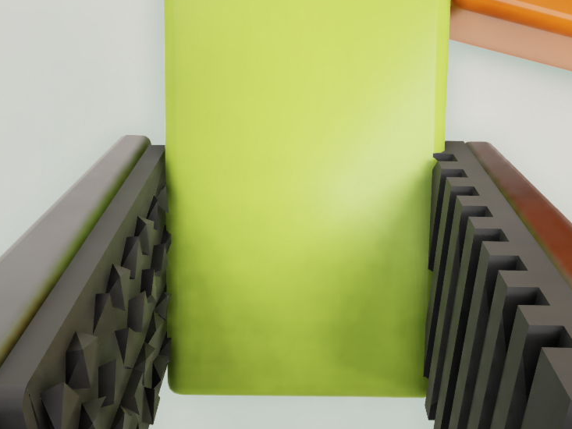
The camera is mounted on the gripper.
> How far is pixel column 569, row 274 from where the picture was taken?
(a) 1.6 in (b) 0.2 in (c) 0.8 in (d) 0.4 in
(a)
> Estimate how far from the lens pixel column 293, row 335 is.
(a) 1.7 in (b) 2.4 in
(b)
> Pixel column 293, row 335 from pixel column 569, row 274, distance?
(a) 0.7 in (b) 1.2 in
(b)
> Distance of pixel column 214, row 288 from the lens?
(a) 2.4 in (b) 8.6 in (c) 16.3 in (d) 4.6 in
(a)
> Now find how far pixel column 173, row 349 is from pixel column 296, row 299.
0.6 in
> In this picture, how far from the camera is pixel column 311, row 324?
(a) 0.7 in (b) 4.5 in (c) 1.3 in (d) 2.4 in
(d)
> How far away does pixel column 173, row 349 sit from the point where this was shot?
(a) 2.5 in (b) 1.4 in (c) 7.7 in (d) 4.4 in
(a)
